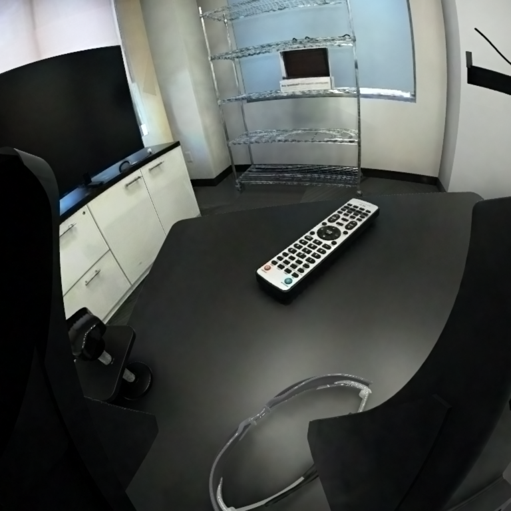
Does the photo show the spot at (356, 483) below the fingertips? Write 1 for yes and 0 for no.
1.
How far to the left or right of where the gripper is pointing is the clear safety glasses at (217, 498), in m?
It's 0.015 metres left.
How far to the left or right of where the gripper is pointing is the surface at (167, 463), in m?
It's 0.059 metres left.
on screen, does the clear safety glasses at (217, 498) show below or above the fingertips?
In the picture, the clear safety glasses at (217, 498) is below the fingertips.
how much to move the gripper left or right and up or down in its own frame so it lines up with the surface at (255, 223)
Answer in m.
Shift 0.012 metres right and 0.115 metres up.
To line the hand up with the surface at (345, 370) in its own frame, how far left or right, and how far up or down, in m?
Go 0.088 metres right and 0.020 metres down.
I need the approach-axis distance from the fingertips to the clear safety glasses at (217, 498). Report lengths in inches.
The clear safety glasses at (217, 498): 0.5 inches.
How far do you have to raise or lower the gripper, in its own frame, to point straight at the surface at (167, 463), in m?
Go 0.087 metres down.
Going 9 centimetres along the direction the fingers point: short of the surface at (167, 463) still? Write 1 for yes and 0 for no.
0
